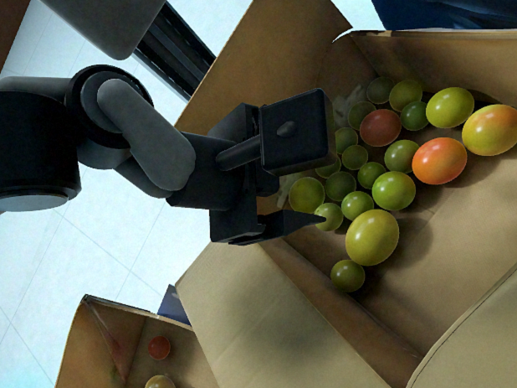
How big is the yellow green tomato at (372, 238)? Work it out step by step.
True size ≈ 6.1 cm
Edge pixels: (372, 209), (372, 265)
Size in pixels = 265 - 209 = 56 px
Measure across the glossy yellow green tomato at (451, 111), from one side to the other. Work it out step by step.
True size ≈ 4.1 cm
Edge pixels: (441, 90), (458, 124)
Size in pixels = √((458 - 441)² + (124 - 90)²) = 38 px
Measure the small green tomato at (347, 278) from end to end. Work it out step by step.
True size ≈ 3.7 cm
Edge pixels: (347, 259), (347, 292)
Size in pixels = 292 - 259 = 33 px
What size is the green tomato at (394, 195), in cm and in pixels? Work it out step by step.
True size ≈ 4.3 cm
Edge pixels: (394, 171), (394, 210)
Size in pixels = 210 - 171 = 39 px
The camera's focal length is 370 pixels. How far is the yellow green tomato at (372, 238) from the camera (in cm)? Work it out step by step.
Depth = focal length × true size / size in pixels = 370 × 6.1 / 56 = 40.3 cm
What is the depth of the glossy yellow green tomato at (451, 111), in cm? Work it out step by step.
Depth = focal length × true size / size in pixels = 370 × 4.1 / 38 = 39.9 cm
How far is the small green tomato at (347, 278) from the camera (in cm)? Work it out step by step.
Depth = focal length × true size / size in pixels = 370 × 3.7 / 33 = 41.5 cm
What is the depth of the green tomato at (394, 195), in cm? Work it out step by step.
Depth = focal length × true size / size in pixels = 370 × 4.3 / 39 = 40.8 cm
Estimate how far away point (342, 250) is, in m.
0.468
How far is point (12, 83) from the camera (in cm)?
22.4
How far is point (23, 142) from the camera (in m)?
0.205
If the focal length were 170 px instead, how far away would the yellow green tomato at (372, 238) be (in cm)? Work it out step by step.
Depth = focal length × true size / size in pixels = 170 × 6.1 / 56 = 18.5 cm
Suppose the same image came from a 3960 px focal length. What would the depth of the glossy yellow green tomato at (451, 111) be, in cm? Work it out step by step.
Depth = focal length × true size / size in pixels = 3960 × 4.1 / 38 = 427.3 cm
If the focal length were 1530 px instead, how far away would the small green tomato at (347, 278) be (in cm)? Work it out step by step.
Depth = focal length × true size / size in pixels = 1530 × 3.7 / 33 = 171.5 cm
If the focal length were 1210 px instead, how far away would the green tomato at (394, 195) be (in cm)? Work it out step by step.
Depth = focal length × true size / size in pixels = 1210 × 4.3 / 39 = 133.4 cm
